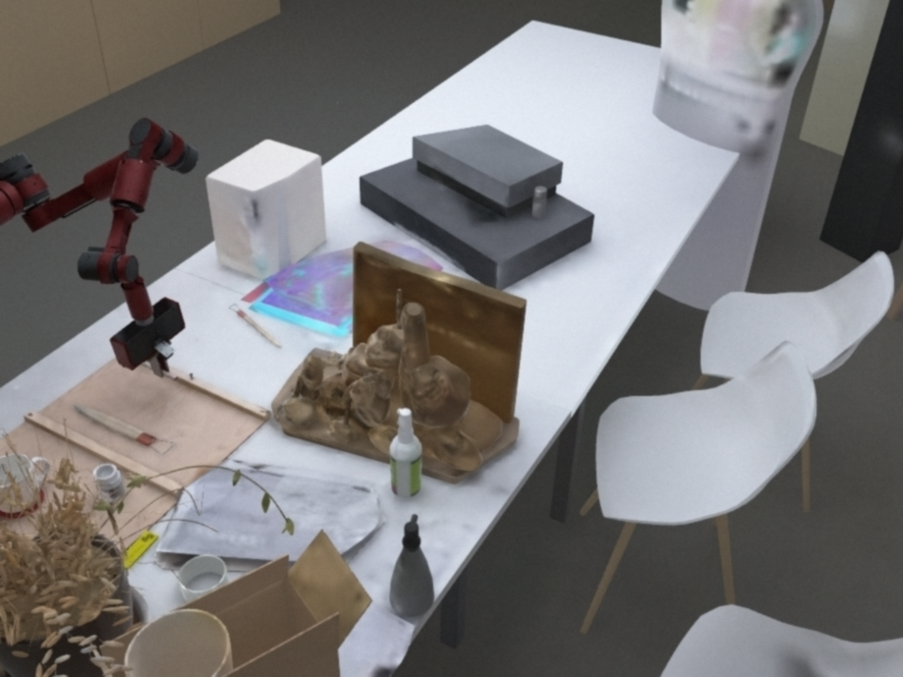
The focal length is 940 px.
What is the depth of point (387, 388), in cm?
193.3
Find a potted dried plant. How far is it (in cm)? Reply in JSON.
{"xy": [62, 617], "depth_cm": 131.8}
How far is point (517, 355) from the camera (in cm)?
200.1
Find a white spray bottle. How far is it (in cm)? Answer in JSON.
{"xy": [403, 470], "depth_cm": 189.0}
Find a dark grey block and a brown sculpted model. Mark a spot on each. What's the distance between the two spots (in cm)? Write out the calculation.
Dark grey block: at (455, 229), depth ≈ 263.4 cm
Brown sculpted model: at (464, 418), depth ≈ 201.8 cm
Offset in the image plane ≈ 45.4 cm
Depth offset = 263.4 − 201.8 = 61.6 cm
Distance = √(offset in the image plane² + depth offset²) = √(45.4² + 61.6²) = 76.5 cm
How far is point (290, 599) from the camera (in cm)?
155.0
